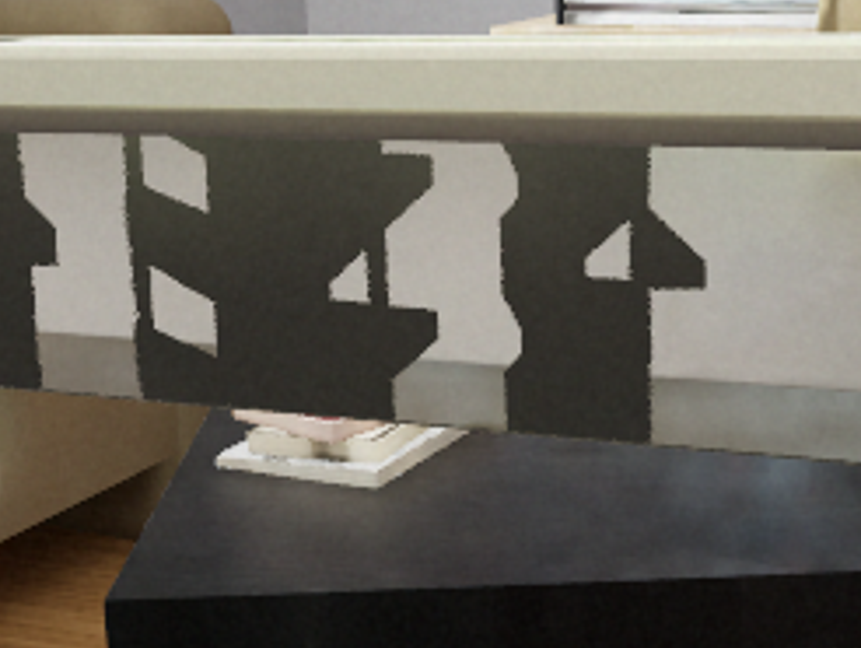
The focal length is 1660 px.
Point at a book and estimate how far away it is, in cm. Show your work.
Position in the image: (362, 450)
Endpoints: (249, 443), (409, 443)
Span in pixels = 409 - 249 = 160 px
Real span ≈ 11.4 cm
Distance from the camera = focal length * real span / span in pixels = 1660 * 11.4 / 160 = 118.3 cm
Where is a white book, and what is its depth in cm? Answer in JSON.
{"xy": [239, 457], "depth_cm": 119.3}
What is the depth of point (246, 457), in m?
1.191
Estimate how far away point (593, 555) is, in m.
1.014
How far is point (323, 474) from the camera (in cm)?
116.4
